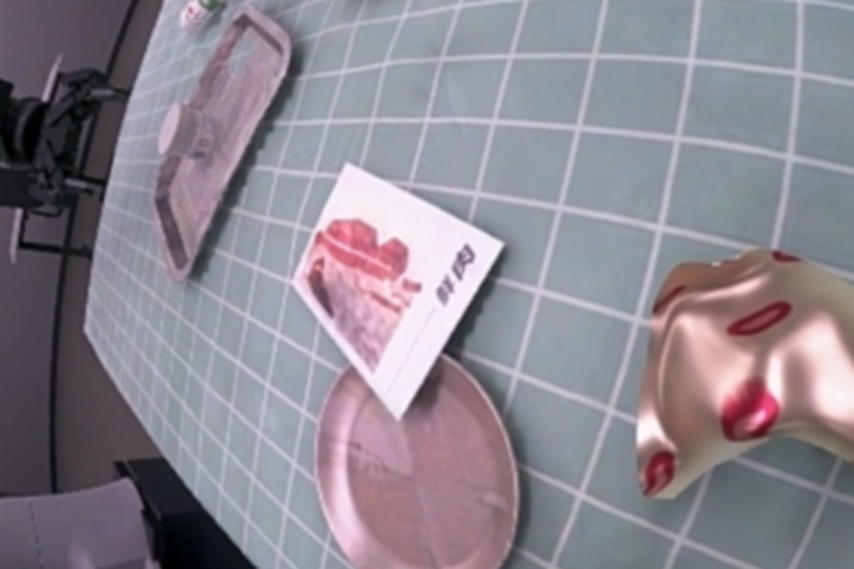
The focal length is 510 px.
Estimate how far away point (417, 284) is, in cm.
25.2
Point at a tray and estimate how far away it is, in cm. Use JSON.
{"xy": [177, 182], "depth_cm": 49.8}
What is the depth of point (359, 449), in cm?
28.3
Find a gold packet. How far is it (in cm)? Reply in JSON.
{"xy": [716, 323], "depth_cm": 11.8}
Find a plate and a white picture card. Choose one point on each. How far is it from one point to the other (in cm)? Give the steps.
Plate: at (436, 470), depth: about 24.7 cm
White picture card: at (379, 270), depth: about 27.2 cm
Difference in the image plane: about 10.6 cm
Depth difference = 27.2 - 24.7 = 2.5 cm
Total distance = sqrt(difference in the image plane^2 + depth difference^2) = sqrt(10.6^2 + 2.5^2) = 10.9 cm
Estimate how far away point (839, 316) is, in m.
0.10
